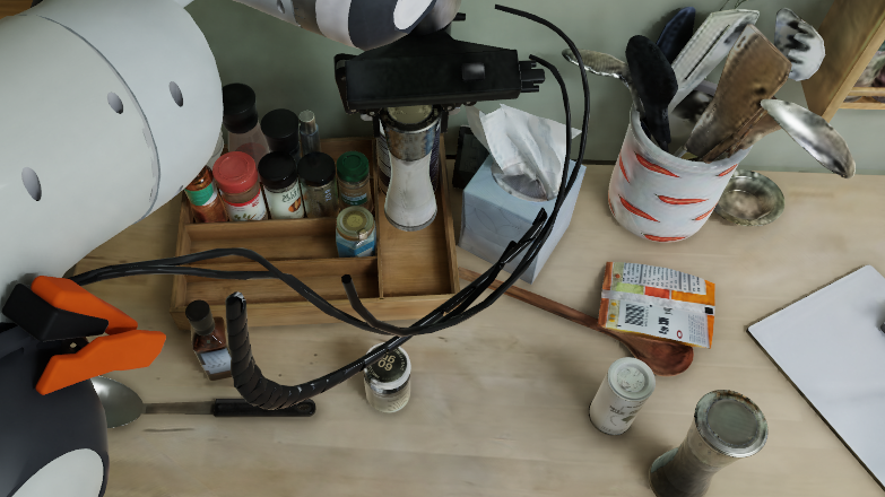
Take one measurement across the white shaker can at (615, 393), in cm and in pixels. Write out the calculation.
Real span ≈ 4.8 cm
Edge pixels: (600, 385), (641, 407)
Span in pixels = √((641 - 600)² + (407 - 385)²) = 47 px
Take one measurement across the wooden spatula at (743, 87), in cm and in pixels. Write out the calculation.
Real span ≈ 14.7 cm
Edge pixels: (700, 158), (771, 43)
Span in pixels = √((771 - 700)² + (158 - 43)²) = 135 px
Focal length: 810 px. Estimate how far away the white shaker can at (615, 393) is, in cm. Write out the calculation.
Depth = focal length × real span / span in pixels = 810 × 4.8 / 47 = 82.7 cm
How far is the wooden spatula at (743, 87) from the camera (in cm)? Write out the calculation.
Depth = focal length × real span / span in pixels = 810 × 14.7 / 135 = 88.2 cm
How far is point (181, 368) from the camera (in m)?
1.018
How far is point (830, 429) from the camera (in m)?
0.940
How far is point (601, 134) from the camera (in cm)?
112.2
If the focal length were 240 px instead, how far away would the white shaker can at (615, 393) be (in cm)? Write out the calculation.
Depth = focal length × real span / span in pixels = 240 × 4.8 / 47 = 24.5 cm
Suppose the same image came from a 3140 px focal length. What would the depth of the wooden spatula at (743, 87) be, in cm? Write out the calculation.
Depth = focal length × real span / span in pixels = 3140 × 14.7 / 135 = 341.9 cm
